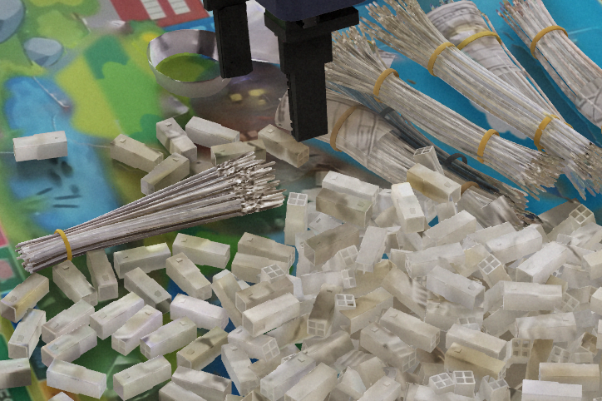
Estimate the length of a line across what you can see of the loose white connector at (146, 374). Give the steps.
Real size ≈ 2.8 cm
Edge pixels: (114, 390), (170, 364)
Size in pixels = √((170 - 114)² + (390 - 364)²) = 62 px
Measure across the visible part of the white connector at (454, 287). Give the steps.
Real size ≈ 2.8 cm
Edge pixels: (427, 274), (483, 301)
Size in pixels = √((483 - 427)² + (301 - 274)²) = 62 px
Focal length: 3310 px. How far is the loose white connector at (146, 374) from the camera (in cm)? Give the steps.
Depth = focal length × real size / size in pixels = 3310 × 2.8 / 62 = 149.5 cm
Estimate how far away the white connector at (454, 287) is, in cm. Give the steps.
Depth = focal length × real size / size in pixels = 3310 × 2.8 / 62 = 149.5 cm
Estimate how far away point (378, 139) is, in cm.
162.7
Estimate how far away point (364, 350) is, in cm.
152.2
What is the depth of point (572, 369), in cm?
146.5
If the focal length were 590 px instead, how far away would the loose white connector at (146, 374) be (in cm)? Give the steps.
Depth = focal length × real size / size in pixels = 590 × 2.8 / 62 = 26.6 cm
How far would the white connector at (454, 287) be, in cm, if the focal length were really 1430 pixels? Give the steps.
Depth = focal length × real size / size in pixels = 1430 × 2.8 / 62 = 64.6 cm
